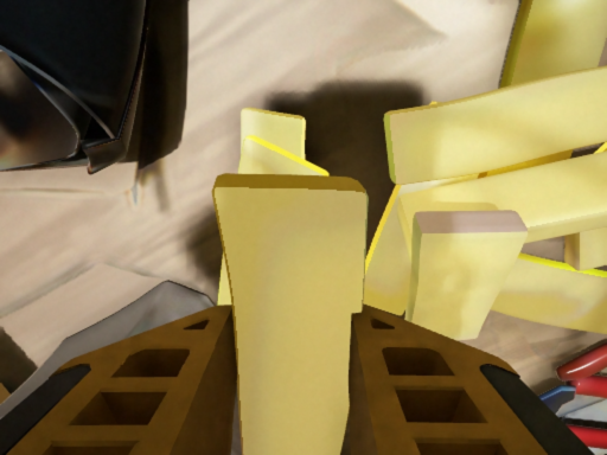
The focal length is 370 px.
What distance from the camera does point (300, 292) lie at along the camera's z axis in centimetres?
8.2

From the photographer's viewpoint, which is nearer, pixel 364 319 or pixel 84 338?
pixel 364 319

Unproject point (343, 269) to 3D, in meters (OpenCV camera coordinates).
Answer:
(0.008, 0.009, 0.079)

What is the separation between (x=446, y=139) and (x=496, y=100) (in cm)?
1.9

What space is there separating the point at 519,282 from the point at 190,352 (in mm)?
148

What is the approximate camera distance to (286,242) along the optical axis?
77mm

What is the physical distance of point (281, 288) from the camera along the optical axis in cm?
8.1

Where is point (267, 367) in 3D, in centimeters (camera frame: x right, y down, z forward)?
(-0.9, 3.4, 9.1)

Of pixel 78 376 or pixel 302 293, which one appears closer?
pixel 78 376

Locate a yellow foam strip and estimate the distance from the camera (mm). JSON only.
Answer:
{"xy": [454, 254], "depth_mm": 111}

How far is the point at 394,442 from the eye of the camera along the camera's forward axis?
0.047 meters

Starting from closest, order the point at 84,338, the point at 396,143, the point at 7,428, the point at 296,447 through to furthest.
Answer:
1. the point at 7,428
2. the point at 296,447
3. the point at 396,143
4. the point at 84,338

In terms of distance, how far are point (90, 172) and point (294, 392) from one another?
9.2 cm

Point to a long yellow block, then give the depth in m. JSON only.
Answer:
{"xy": [295, 283], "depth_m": 0.081}

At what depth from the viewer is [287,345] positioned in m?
0.088

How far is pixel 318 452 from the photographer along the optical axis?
0.104 metres

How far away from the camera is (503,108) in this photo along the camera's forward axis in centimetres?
12.2

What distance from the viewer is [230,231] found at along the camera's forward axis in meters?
0.076
